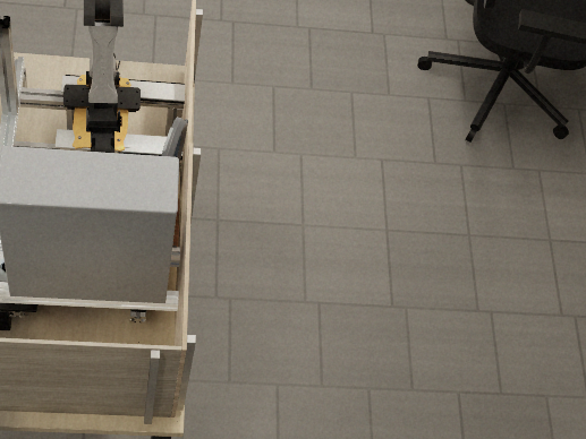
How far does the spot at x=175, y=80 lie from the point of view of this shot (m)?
3.25 meters.
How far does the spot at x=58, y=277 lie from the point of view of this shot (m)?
2.56 meters.
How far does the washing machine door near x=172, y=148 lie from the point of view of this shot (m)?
2.57 meters.
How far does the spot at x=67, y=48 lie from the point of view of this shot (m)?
4.17 meters.
